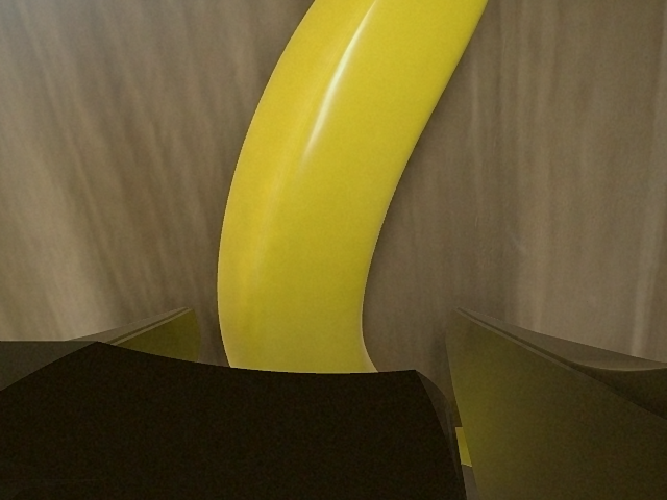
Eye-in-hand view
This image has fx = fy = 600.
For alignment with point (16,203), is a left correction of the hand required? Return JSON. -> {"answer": true}
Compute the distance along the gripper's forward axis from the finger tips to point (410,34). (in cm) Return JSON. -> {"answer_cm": 2.1}
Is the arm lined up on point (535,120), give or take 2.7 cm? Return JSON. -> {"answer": false}
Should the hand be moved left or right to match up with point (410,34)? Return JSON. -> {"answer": "right"}
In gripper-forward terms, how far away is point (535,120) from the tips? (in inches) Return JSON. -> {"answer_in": 2.2}
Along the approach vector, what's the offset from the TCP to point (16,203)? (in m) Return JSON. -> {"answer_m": 0.017}
